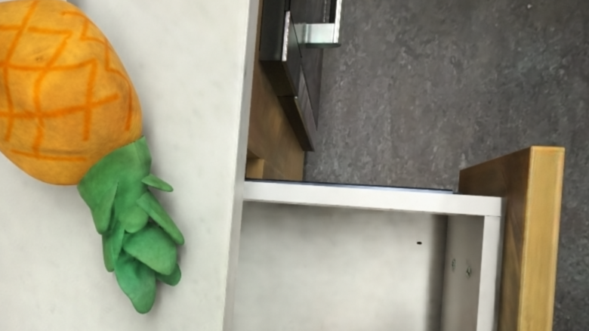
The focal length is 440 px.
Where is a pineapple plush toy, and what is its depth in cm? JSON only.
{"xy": [50, 62], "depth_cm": 18.4}
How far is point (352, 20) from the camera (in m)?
1.103
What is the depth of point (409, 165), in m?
1.070
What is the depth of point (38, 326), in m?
0.279
